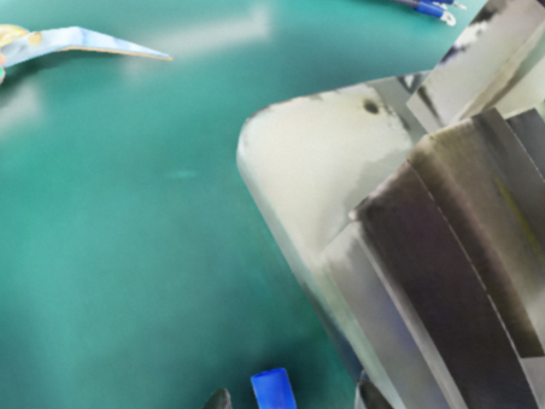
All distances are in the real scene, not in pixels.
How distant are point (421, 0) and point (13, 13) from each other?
0.969ft

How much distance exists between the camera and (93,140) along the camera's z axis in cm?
14.2

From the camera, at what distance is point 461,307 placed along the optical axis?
0.238 feet

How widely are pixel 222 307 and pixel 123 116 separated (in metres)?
0.097

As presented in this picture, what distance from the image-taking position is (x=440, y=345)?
0.272 feet

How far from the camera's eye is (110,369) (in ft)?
0.348

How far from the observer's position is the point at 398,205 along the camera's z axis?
0.082 metres

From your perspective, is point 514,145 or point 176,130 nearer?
point 514,145

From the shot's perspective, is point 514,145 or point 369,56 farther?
point 369,56

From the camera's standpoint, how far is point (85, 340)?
0.108 meters

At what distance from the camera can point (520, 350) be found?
5.9 centimetres

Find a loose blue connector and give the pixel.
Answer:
(268, 387)

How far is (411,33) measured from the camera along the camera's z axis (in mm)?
224

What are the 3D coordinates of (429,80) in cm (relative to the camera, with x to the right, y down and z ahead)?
(7.1, -5.8, 14.4)

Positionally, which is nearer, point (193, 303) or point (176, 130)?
point (193, 303)

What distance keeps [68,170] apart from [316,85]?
128mm

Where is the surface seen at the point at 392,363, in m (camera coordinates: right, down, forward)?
(0.039, 0.051, 0.101)

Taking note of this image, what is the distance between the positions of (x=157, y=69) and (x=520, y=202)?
0.543ft
